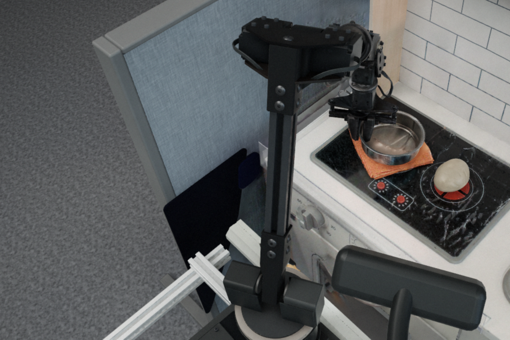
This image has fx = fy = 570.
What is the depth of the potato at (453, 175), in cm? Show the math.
True size: about 5.0 cm
Edge pixels: (434, 175), (469, 175)
Size in pixels = 469 - 434 = 35 px
Distance = focal length * true size / size in pixels = 570 * 5.0 / 35 = 81.4 cm
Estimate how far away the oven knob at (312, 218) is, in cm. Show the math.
True size: about 4.1 cm
Edge pixels: (309, 203), (315, 228)
Size in pixels = sqrt((315 - 309)^2 + (228 - 203)^2) = 26 px
Distance = focal length * true size / size in pixels = 570 * 4.1 / 26 = 89.9 cm
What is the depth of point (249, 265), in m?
0.606
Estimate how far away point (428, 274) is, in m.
0.335
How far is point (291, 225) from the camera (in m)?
0.570
